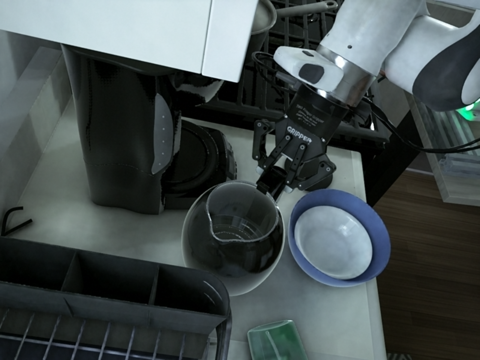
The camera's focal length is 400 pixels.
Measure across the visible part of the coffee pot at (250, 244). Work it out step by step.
Physical size ~ 16.8 cm
Edges: (230, 295), (235, 180)
Size in the image = sqrt((235 - 230)**2 + (295 - 180)**2) = 115 px
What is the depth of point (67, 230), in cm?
63.5
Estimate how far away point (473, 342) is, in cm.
165.6
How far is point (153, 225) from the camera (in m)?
0.67
